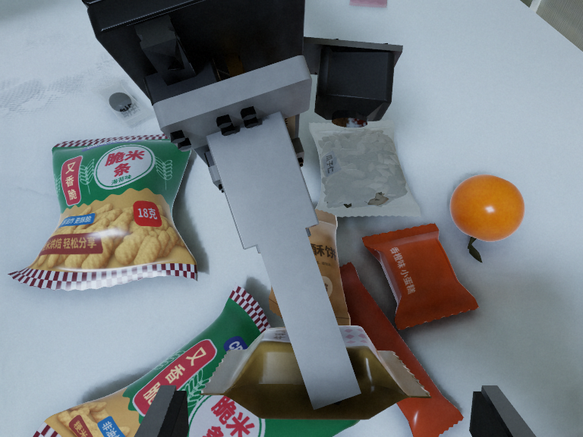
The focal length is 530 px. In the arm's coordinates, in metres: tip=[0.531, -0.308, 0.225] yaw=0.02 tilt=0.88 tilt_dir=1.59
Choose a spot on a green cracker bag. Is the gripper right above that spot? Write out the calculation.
Green cracker bag: at (118, 208)
Spot straight below the gripper: below the picture
Offset right in the picture ≈ -0.116 m
Offset up in the picture ≈ 0.150 m
Picture right, in the arm's axes = (cos(yaw), sin(yaw)) = (cos(0.02), sin(0.02)) = (1.000, 0.020)
Picture up, in the arm's axes = (-sin(yaw), cos(yaw)) = (-0.020, 1.000)
Move = offset right × picture right + offset up × picture up = -0.116 × (1.000, 0.020) + 0.150 × (-0.020, 1.000) = (-0.119, 0.148) m
Goal = tip + move = (0.531, -0.308) + (-0.119, 0.148) = (0.412, -0.160) m
Distance to move = √((-0.119)² + 0.148²) = 0.190 m
Lined up (within 0.02 m)? 0.190 ≥ 0.02, so no
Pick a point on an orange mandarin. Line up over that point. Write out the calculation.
Orange mandarin: at (475, 210)
Spot straight below the gripper: below the picture
Offset right in the picture ≈ 0.104 m
Offset up in the picture ≈ 0.152 m
Picture right, in the arm's axes = (cos(yaw), sin(yaw)) = (cos(0.02), sin(0.02)) = (1.000, 0.020)
Picture up, in the arm's axes = (-sin(yaw), cos(yaw)) = (-0.020, 1.000)
Move = offset right × picture right + offset up × picture up = 0.104 × (1.000, 0.020) + 0.152 × (-0.020, 1.000) = (0.101, 0.154) m
Goal = tip + move = (0.531, -0.308) + (0.101, 0.154) = (0.632, -0.154) m
Distance to move = √(0.101² + 0.154²) = 0.184 m
Lined up before the move (within 0.02 m)? 0.184 ≥ 0.02, so no
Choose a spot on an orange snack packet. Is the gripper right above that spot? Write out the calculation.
Orange snack packet: at (418, 258)
Spot straight below the gripper: below the picture
Offset right in the picture ≈ 0.069 m
Offset up in the picture ≈ 0.128 m
Picture right, in the arm's axes = (cos(yaw), sin(yaw)) = (cos(0.02), sin(0.02)) = (1.000, 0.020)
Picture up, in the arm's axes = (-sin(yaw), cos(yaw)) = (-0.020, 1.000)
Move = offset right × picture right + offset up × picture up = 0.069 × (1.000, 0.020) + 0.128 × (-0.020, 1.000) = (0.066, 0.129) m
Goal = tip + move = (0.531, -0.308) + (0.066, 0.129) = (0.597, -0.179) m
Distance to move = √(0.066² + 0.129²) = 0.145 m
Lined up (within 0.02 m)? 0.145 ≥ 0.02, so no
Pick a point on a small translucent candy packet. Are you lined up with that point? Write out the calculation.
Small translucent candy packet: at (127, 112)
Spot straight below the gripper: below the picture
Offset right in the picture ≈ -0.140 m
Offset up in the picture ≈ 0.267 m
Picture right, in the arm's axes = (cos(yaw), sin(yaw)) = (cos(0.02), sin(0.02)) = (1.000, 0.020)
Picture up, in the arm's axes = (-sin(yaw), cos(yaw)) = (-0.020, 1.000)
Move = offset right × picture right + offset up × picture up = -0.140 × (1.000, 0.020) + 0.267 × (-0.020, 1.000) = (-0.145, 0.264) m
Goal = tip + move = (0.531, -0.308) + (-0.145, 0.264) = (0.386, -0.044) m
Distance to move = √((-0.145)² + 0.264²) = 0.301 m
Lined up (within 0.02 m)? 0.301 ≥ 0.02, so no
